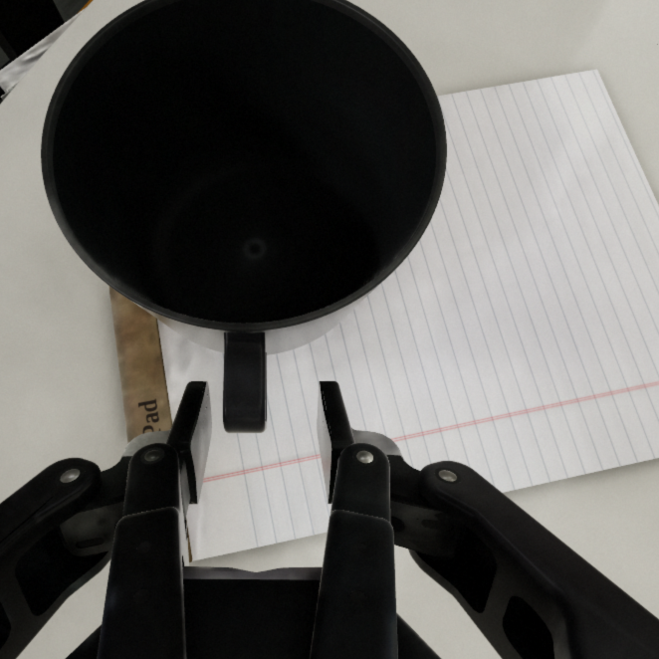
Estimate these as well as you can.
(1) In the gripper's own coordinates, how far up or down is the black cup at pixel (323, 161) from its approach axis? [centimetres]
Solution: 8.2 up
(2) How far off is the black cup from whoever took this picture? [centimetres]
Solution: 20.7
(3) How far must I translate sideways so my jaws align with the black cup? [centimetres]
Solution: 2.9 right
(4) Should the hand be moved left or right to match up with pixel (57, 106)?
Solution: left
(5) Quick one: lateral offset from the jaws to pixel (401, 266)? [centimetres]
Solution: 7.0 right
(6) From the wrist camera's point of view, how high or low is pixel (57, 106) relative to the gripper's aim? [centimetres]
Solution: 9.8 up
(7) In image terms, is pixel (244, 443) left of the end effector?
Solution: Yes.
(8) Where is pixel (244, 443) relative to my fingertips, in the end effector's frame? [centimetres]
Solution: 1.0 left, 4.1 down, 2.9 forward
